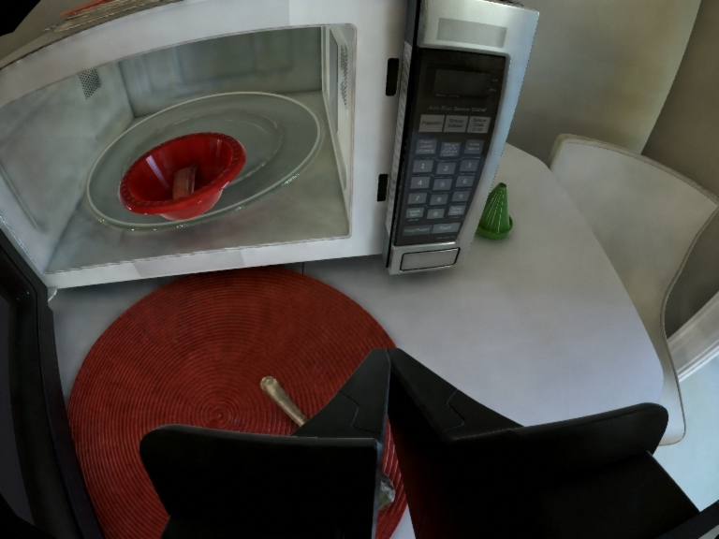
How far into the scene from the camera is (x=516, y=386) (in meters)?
0.323

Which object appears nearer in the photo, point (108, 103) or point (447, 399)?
point (447, 399)

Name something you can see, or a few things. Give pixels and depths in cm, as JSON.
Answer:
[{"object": "red bowl", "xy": [141, 196], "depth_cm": 33.5}, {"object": "utensil", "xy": [284, 400], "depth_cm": 30.5}]

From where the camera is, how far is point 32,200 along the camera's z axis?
30.6 cm

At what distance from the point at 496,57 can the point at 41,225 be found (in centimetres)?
53.1

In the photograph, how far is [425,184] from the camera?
0.955 ft

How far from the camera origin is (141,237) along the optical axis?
36.2 centimetres

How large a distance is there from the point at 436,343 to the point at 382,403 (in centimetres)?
30.2

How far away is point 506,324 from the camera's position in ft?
1.222

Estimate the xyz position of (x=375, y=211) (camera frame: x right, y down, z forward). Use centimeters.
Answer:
(1.6, -5.8, 34.5)

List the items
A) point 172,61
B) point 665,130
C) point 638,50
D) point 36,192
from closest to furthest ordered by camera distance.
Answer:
point 36,192
point 172,61
point 638,50
point 665,130

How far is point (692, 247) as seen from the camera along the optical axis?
1.977 ft

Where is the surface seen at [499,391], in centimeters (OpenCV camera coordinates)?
(14.0, 12.2, 32.0)

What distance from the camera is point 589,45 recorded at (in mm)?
580

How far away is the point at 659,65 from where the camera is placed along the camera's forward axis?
1.889 ft

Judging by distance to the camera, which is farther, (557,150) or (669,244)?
(669,244)

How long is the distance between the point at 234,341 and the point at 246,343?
0.014 m

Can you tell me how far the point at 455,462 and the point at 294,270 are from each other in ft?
1.232
